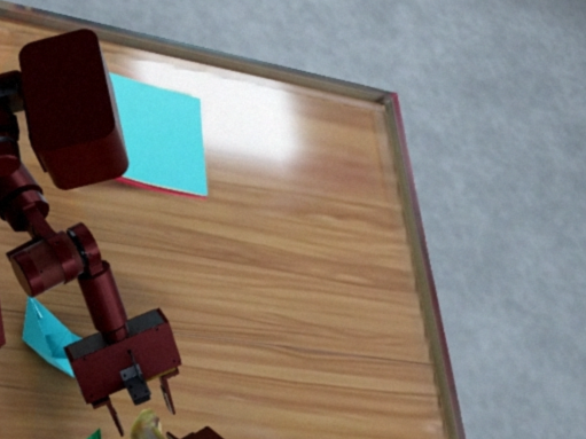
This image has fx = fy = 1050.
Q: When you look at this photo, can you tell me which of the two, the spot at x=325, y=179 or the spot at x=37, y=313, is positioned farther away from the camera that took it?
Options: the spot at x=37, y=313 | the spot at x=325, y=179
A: the spot at x=325, y=179
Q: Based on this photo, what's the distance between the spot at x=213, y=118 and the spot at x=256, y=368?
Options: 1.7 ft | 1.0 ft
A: 1.7 ft
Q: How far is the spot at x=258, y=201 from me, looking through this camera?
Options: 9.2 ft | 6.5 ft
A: 6.5 ft
